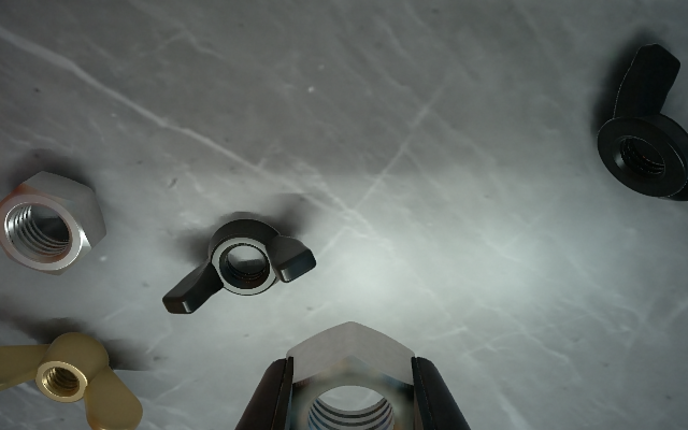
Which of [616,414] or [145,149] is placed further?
[616,414]

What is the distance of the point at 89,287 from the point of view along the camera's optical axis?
16.2 centimetres

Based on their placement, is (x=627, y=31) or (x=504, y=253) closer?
(x=627, y=31)

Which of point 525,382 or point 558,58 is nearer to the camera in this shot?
point 558,58

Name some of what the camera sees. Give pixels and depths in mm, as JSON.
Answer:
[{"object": "brass wing nut", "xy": [49, 366], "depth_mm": 158}, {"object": "black wing nut", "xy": [615, 142], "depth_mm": 132}]

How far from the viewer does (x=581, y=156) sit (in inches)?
5.56

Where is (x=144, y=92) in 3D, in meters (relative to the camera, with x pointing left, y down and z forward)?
(0.049, -0.030, 0.138)

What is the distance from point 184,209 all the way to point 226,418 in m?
0.074

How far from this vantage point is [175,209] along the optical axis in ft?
0.494

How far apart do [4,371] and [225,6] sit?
0.376 ft

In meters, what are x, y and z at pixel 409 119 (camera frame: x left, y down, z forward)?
(-0.016, -0.024, 0.139)

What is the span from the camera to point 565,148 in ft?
0.461

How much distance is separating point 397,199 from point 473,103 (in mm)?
31

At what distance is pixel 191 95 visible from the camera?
13.8cm

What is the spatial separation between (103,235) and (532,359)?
12.8 cm

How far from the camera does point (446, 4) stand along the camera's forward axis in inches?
5.03

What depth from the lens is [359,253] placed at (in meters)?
0.154

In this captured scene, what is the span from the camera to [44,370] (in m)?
0.159
